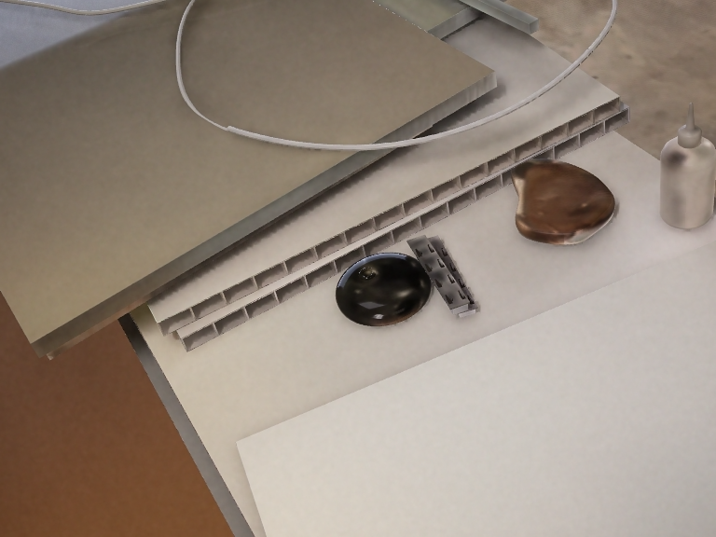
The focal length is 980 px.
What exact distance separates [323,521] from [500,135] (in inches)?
16.76

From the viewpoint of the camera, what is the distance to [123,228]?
0.88m

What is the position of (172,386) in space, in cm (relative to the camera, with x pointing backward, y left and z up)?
(-83.4, 15.9, -10.1)

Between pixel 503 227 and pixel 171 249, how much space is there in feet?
0.99

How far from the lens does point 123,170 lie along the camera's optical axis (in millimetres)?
944

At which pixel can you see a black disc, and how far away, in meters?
[373,293], 0.845 meters

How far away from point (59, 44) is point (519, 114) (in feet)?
1.84

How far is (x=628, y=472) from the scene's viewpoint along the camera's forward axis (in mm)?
669

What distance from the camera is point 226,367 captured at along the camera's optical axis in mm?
837

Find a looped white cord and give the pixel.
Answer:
(261, 137)

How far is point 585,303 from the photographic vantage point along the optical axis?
787 millimetres

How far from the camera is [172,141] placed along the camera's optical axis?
0.96 m

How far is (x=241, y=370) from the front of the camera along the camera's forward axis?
0.83m

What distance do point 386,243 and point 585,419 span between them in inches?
11.00

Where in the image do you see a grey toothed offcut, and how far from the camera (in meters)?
(448, 285), 0.829 meters

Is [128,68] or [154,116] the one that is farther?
[128,68]

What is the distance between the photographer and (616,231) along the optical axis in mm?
865

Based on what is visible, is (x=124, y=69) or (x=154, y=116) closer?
(x=154, y=116)

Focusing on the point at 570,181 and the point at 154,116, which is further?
the point at 154,116

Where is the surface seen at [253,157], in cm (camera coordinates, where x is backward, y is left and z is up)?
(-91.9, 9.9, 10.5)

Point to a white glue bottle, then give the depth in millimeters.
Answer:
[688, 177], 808 millimeters
